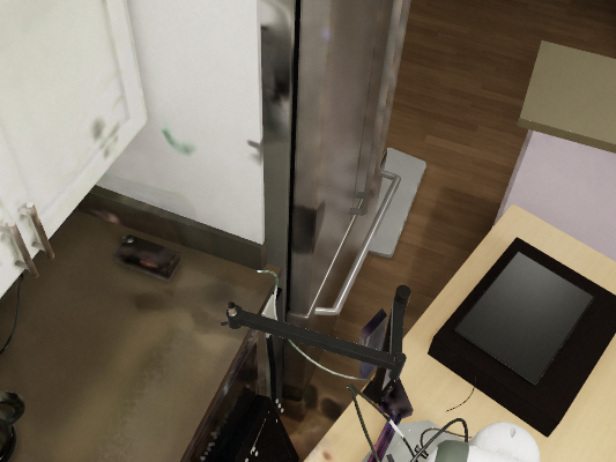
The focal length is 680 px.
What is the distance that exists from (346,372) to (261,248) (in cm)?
107.4

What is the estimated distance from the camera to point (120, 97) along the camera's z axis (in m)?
1.475

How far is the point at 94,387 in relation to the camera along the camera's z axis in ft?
5.406

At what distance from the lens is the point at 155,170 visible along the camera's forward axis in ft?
5.797

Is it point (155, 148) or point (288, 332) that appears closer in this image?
point (288, 332)

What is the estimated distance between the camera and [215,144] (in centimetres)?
159.8

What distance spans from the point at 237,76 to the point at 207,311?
2.186ft

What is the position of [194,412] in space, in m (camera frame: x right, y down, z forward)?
(-0.268, 0.430, 1.616)

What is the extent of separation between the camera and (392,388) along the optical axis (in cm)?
168.6

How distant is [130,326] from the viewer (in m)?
1.760

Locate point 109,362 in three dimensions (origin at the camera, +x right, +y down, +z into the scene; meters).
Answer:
(-0.491, 0.324, 1.693)

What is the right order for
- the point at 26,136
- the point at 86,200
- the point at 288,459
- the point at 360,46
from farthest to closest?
the point at 288,459, the point at 86,200, the point at 360,46, the point at 26,136

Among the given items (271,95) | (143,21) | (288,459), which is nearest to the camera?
(143,21)

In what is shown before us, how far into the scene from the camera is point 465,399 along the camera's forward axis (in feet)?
5.667

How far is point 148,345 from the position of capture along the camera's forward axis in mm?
1726

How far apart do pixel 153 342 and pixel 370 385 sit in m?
0.560

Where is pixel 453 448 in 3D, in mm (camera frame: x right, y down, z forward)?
(188, 281, 878)

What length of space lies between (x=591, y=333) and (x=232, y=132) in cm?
105.1

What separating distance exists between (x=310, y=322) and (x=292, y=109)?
0.859 meters

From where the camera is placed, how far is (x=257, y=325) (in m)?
1.316

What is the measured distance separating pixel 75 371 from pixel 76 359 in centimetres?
3.2

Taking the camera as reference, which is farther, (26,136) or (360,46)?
(360,46)

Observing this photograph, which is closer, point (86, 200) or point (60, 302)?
point (60, 302)
